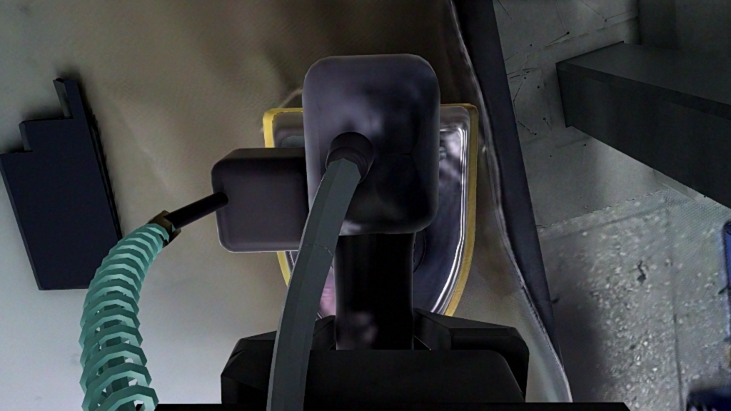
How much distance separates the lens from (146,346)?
365mm

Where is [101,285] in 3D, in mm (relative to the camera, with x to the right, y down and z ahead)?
(-63, 19, 117)

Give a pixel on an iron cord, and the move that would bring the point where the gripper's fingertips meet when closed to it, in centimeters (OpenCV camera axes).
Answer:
(338, 174), offset (-1.0, -5.8, -8.2)

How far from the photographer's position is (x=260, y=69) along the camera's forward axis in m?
0.295

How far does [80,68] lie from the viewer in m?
0.289

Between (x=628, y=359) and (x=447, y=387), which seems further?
(x=628, y=359)

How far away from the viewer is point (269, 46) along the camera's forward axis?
0.290 m

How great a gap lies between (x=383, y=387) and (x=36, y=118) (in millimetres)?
290

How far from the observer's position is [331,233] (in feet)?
0.367

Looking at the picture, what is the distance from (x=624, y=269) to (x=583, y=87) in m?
0.729

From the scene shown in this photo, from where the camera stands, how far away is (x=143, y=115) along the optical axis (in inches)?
11.85

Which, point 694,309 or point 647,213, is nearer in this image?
point 647,213

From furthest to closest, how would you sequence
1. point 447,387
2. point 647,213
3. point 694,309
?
1. point 694,309
2. point 647,213
3. point 447,387

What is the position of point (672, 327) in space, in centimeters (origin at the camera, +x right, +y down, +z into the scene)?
(87.2, 34.6, 140.4)

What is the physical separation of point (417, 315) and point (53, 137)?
24.9 centimetres

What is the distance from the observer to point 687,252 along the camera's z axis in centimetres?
131.2

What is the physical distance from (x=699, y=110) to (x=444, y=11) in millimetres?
393

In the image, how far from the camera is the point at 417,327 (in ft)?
0.592
